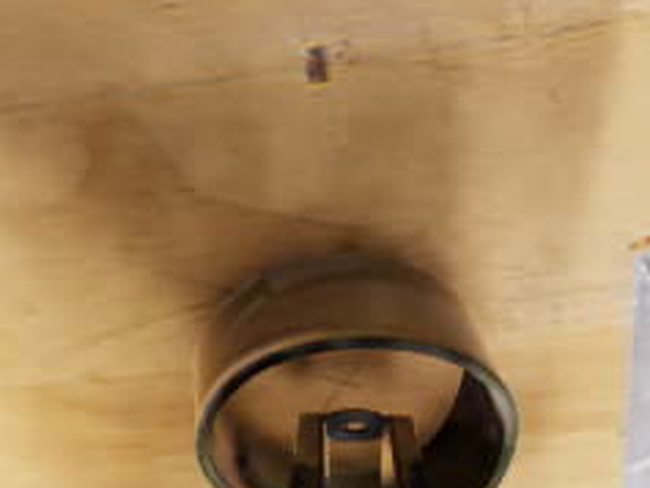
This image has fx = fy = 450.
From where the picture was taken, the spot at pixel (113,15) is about 9.2 centimetres away.
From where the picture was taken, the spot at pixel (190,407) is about 13.5 centimetres away.
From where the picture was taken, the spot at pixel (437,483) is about 12.7 centimetres away.
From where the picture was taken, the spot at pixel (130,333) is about 12.3 centimetres away.
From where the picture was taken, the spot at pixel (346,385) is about 13.0 centimetres away.
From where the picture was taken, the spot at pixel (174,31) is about 9.3 centimetres away.
